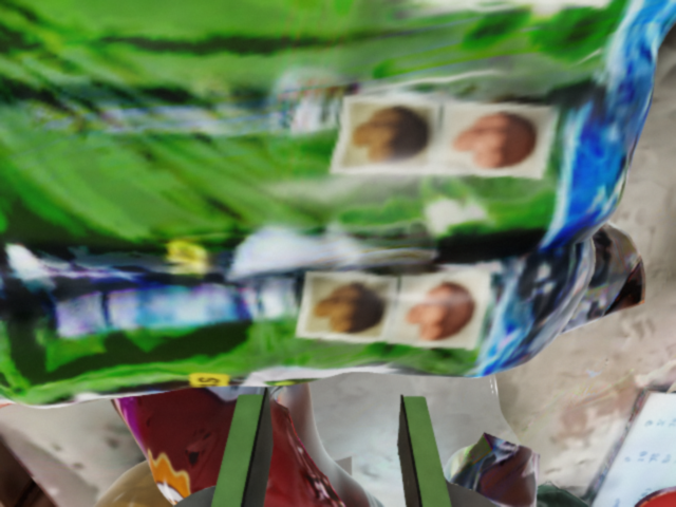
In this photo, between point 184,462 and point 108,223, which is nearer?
point 108,223

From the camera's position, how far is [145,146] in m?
0.096

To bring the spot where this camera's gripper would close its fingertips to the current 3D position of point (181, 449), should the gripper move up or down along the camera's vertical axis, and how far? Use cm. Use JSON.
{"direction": "down", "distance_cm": 3.7}

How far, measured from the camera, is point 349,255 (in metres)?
0.105

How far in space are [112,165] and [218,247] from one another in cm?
3.0

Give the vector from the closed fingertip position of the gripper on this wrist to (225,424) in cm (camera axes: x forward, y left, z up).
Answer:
(6.0, 4.8, -2.6)

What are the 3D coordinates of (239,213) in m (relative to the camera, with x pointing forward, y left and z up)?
(0.097, 0.023, 0.009)

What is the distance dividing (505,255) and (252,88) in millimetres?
74

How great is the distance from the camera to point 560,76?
93mm

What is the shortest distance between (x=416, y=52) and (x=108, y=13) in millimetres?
65

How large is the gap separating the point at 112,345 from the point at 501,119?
120mm

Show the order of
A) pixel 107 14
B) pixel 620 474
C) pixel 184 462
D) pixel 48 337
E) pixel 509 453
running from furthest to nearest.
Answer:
pixel 620 474 > pixel 509 453 > pixel 184 462 > pixel 48 337 > pixel 107 14

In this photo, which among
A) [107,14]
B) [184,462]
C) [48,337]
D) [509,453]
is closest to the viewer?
[107,14]

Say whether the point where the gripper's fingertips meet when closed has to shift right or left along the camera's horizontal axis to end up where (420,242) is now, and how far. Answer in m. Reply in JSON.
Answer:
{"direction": "right", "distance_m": 0.021}

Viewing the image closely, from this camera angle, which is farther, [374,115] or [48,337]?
[48,337]

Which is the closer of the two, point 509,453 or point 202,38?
point 202,38

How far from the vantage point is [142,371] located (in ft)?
0.432

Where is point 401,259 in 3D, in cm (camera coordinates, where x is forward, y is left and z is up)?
(10.8, -1.6, -0.1)

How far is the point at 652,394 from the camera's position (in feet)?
0.823

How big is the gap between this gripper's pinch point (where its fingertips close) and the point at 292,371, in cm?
1.9

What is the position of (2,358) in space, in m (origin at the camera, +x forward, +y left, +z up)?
(0.119, 0.095, -0.030)

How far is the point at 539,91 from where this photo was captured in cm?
9.3

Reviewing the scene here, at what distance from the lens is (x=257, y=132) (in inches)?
3.76

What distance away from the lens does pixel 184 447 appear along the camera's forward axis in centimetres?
18.3

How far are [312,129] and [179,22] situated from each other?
3.5 cm

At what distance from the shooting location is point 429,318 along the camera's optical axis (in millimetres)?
110
